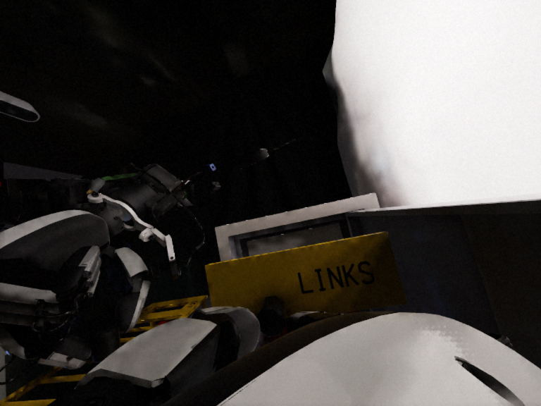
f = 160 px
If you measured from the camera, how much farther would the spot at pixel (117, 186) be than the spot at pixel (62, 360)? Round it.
It's 12 centimeters farther away.
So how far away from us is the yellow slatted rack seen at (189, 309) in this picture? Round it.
It's 23 centimeters away.
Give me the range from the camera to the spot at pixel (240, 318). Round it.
About 10 centimeters.
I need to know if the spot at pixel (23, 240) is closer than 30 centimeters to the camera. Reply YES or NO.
YES
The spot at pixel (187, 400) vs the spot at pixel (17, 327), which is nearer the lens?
It looks like the spot at pixel (187, 400) is nearer.
